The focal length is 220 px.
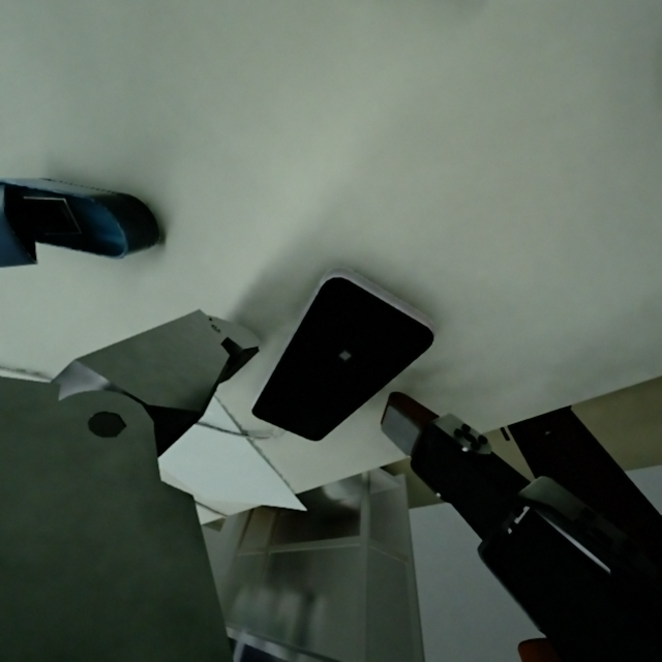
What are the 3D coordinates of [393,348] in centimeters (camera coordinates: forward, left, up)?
(12.4, -3.6, -1.0)

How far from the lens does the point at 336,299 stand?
0.365 ft

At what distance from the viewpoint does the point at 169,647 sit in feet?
0.080

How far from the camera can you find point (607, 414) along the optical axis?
110.4 cm

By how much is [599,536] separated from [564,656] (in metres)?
0.039

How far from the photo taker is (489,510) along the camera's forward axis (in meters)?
0.095

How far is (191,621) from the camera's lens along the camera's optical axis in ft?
0.089

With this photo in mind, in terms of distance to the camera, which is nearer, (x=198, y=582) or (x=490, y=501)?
(x=198, y=582)

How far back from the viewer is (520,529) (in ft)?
0.286

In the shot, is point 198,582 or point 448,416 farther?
point 448,416

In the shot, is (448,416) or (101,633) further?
(448,416)

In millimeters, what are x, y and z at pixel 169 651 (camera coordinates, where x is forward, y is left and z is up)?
(24, 18, -35)

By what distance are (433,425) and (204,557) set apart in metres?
0.115

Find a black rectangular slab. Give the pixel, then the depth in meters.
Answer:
(343,333), 0.123 meters

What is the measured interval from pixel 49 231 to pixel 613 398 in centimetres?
180.5

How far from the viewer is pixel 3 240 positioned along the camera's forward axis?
76 mm

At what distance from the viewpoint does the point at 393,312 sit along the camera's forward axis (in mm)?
111

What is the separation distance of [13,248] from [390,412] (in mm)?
182

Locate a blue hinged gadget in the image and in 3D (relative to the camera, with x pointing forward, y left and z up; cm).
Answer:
(64,221), at (11.4, 13.9, 5.7)

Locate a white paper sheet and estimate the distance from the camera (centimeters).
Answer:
[229, 456], 28.3 centimeters
